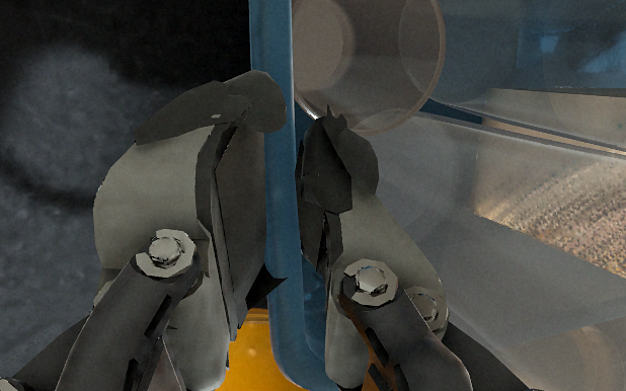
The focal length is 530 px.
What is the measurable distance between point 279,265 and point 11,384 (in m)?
0.063

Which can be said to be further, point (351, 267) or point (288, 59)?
point (288, 59)

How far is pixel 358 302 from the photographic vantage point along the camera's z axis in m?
0.083

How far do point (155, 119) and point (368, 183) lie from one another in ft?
0.137

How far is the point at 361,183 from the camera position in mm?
104

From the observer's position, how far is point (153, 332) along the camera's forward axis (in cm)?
7.3

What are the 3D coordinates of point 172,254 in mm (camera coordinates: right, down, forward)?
(-21, 9, 77)

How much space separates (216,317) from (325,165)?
0.128ft

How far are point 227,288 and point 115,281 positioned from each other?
0.117 ft

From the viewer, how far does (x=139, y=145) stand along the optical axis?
0.087 meters

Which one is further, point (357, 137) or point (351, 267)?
point (357, 137)

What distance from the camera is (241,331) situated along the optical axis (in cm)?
19.8

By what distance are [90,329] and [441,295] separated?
0.191ft

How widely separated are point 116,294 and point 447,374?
0.045 metres

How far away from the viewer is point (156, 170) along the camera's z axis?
0.277 ft

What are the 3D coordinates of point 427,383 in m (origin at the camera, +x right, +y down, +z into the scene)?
(0.014, 0.024, 0.067)

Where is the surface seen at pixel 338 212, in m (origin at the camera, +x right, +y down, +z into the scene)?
(0.005, 0.003, 0.105)

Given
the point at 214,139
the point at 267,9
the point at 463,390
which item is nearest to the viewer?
the point at 463,390

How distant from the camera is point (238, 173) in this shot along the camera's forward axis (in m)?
0.096

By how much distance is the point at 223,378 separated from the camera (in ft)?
0.359

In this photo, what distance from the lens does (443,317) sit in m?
0.090

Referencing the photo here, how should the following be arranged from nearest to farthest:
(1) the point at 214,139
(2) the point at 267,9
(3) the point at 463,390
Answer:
(3) the point at 463,390 → (1) the point at 214,139 → (2) the point at 267,9

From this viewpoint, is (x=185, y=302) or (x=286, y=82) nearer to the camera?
(x=185, y=302)
